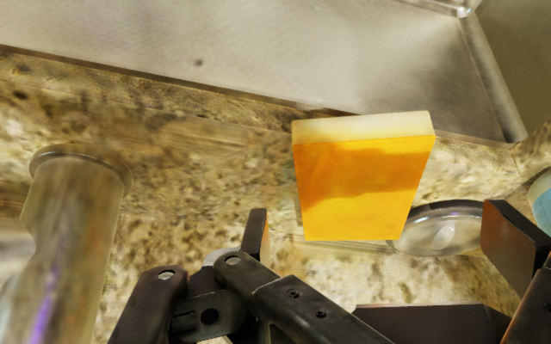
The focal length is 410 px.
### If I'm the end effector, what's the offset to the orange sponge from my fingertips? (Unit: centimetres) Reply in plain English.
The gripper-frame move from the fingertips to the orange sponge is 0.6 cm to the left, 1.1 cm up and 4.2 cm forward.

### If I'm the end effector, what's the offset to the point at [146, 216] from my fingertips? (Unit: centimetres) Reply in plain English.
The gripper-frame move from the fingertips to the point at [146, 216] is 14.0 cm to the left, 5.6 cm down and 10.9 cm forward.

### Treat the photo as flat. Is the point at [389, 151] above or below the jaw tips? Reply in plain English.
The point at [389, 151] appears above the jaw tips in the photo.

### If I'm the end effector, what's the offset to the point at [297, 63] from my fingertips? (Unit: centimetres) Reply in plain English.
The gripper-frame move from the fingertips to the point at [297, 63] is 3.1 cm to the left, 5.5 cm up and 9.4 cm forward.

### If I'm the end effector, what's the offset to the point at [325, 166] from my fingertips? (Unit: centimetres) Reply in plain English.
The gripper-frame move from the fingertips to the point at [325, 166] is 1.6 cm to the left, 0.6 cm up and 4.5 cm forward.

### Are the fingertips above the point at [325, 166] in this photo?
No.

